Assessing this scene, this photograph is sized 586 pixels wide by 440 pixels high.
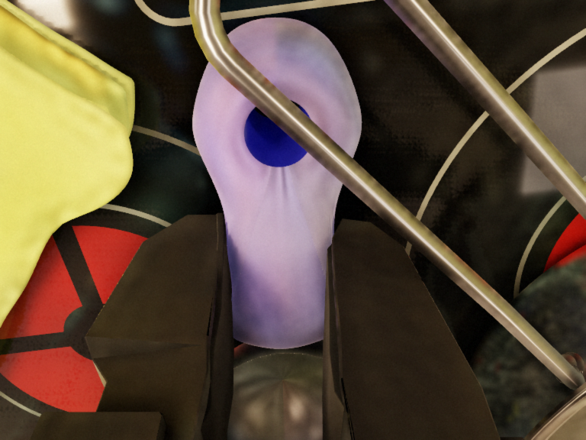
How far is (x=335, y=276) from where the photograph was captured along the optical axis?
0.070 meters

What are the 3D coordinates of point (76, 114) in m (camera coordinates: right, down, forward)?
(-0.029, -0.014, 0.068)

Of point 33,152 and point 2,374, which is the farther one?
point 2,374

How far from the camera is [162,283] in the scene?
0.069 metres

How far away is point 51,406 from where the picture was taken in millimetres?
112

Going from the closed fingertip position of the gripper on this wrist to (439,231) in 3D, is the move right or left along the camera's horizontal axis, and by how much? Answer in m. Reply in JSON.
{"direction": "right", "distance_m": 0.029}

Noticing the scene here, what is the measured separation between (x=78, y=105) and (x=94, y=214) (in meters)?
0.026

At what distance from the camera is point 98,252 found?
92mm

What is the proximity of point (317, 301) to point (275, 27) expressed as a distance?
0.139 feet

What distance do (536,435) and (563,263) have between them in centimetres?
3.2

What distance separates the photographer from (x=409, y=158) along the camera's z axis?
0.086 meters

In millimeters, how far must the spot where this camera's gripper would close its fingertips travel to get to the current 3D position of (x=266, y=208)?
25

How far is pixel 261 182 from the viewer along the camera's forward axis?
0.213ft

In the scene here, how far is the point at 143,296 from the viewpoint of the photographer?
0.067 metres

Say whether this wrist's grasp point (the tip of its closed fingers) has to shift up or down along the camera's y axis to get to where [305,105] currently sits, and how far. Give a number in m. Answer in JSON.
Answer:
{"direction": "up", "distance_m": 0.023}

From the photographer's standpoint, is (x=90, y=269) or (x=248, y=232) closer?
(x=248, y=232)

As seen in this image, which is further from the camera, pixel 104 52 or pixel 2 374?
pixel 2 374

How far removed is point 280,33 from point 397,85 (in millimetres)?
25

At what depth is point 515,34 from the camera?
0.076 metres

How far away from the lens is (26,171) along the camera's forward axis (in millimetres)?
73

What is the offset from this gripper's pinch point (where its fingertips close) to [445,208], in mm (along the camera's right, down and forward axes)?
(30, -11, 0)

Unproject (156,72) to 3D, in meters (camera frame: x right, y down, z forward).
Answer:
(-0.021, -0.023, 0.077)

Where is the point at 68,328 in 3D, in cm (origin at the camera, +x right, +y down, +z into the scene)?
(-4.5, 2.2, 10.1)

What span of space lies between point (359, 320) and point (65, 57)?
5.5 cm
